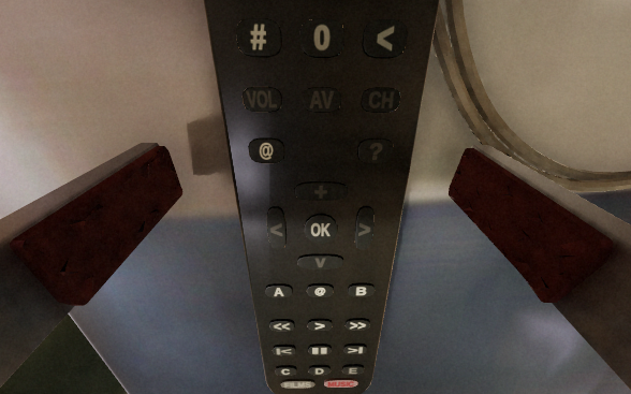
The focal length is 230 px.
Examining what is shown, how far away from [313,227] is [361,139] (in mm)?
30

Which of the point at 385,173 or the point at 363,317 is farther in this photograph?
the point at 363,317

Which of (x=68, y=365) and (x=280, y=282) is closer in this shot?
(x=280, y=282)

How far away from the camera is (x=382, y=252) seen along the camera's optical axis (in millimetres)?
78

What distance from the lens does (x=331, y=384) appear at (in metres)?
0.106

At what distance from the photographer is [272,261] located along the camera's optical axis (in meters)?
0.079

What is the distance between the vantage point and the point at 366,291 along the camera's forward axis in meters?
0.083

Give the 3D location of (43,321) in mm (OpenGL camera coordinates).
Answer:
(-45, -21, -39)

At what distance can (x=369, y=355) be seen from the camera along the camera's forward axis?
3.91 inches

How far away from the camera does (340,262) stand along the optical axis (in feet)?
0.256

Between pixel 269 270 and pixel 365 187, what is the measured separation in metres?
0.044

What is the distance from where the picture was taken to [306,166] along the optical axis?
0.216 ft

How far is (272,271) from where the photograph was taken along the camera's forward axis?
81 mm

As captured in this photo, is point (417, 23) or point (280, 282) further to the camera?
point (280, 282)

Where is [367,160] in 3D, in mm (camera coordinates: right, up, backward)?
(15, 10, -64)

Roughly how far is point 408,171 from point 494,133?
0.040 metres

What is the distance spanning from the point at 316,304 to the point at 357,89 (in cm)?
7.5
